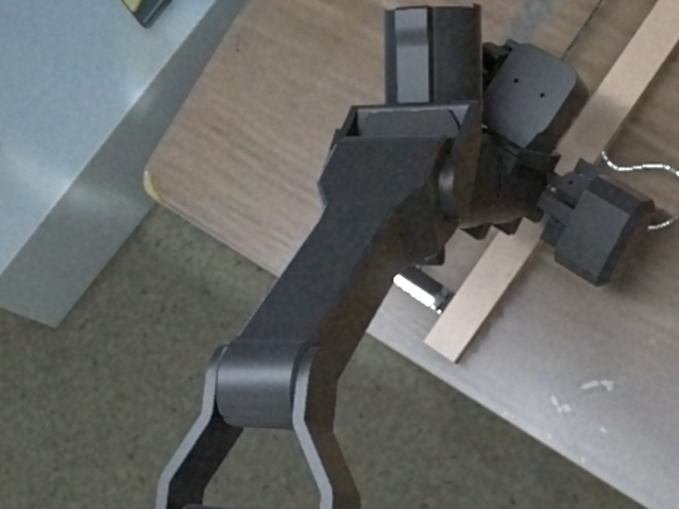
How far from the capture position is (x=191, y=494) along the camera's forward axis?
61.4 centimetres

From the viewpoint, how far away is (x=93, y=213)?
2.016 m

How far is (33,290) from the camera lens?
2.021 m

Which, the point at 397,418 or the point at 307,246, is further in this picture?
the point at 397,418

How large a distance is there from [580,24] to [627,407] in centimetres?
28.0

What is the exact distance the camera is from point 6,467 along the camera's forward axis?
6.863ft

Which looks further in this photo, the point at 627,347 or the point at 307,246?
the point at 627,347

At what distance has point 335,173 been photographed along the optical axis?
2.395ft

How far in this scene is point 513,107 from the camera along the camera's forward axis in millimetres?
853

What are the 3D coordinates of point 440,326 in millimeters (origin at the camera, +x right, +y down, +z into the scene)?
(71, 51, 967)

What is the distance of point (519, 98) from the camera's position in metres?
0.852

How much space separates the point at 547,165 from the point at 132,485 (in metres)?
1.287

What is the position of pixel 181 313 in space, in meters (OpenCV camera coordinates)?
(-0.238, 0.088, 2.050)

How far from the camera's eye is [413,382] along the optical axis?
1889 mm

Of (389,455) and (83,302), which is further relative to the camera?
(83,302)

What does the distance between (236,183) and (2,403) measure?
1178 mm

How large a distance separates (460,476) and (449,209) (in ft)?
3.772
